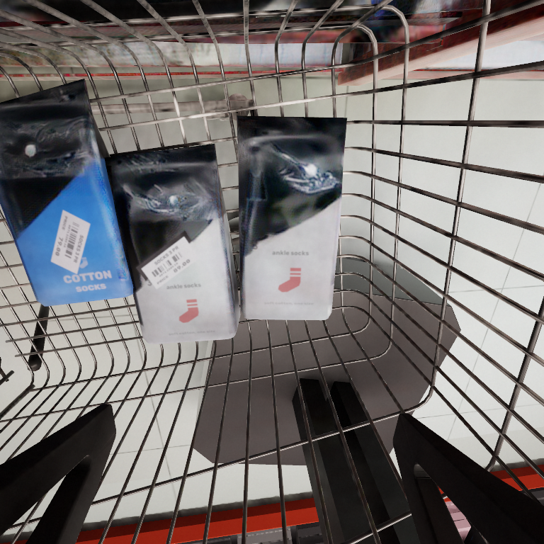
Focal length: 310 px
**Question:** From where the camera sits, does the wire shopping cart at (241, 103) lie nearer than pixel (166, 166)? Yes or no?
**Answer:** No.

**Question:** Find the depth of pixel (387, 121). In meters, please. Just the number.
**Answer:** 0.238

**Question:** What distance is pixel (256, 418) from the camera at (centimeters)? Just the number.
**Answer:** 82.7

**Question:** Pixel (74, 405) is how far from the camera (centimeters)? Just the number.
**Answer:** 103.2

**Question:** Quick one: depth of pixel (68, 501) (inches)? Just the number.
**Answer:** 3.4

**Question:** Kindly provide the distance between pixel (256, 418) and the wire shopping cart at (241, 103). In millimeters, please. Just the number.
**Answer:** 749

